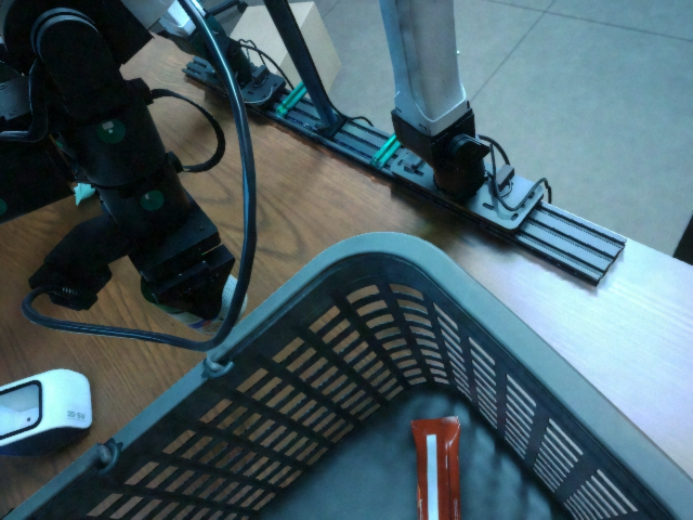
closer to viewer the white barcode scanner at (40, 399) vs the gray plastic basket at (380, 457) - The gray plastic basket.
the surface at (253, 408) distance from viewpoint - 396 mm.
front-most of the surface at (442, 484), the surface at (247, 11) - The surface at (442, 484).
